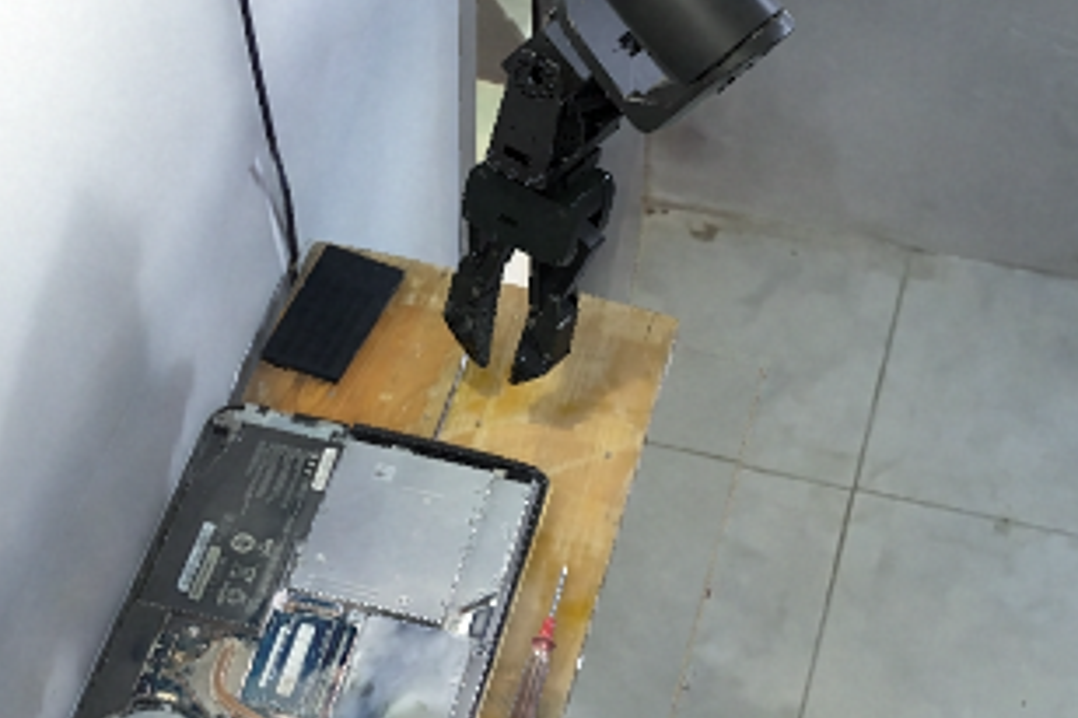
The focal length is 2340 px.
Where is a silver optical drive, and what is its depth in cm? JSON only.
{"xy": [393, 534], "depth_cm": 152.1}
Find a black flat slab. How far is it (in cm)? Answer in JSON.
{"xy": [323, 323], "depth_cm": 165.8}
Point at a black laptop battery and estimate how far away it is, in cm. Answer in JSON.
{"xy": [271, 499], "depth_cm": 153.7}
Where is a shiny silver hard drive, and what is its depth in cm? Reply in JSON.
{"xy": [404, 677], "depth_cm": 145.4}
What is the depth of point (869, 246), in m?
3.316
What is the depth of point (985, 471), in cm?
303.9
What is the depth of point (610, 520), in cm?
155.9
